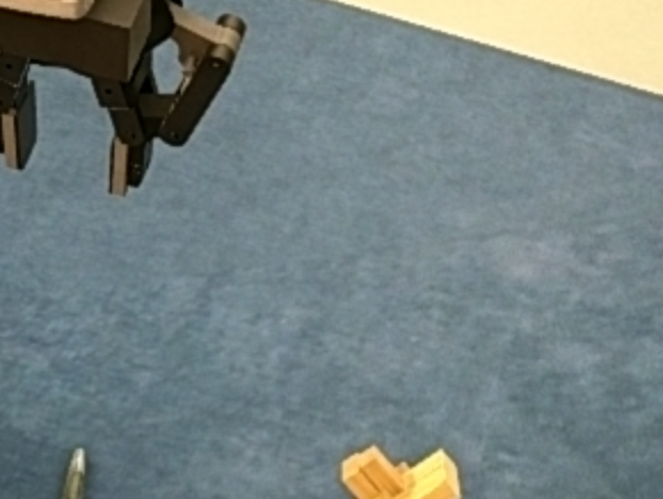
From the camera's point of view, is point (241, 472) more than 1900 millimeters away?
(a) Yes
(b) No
b
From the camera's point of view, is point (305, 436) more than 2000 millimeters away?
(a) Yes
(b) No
b
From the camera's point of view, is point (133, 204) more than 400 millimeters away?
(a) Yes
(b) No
a
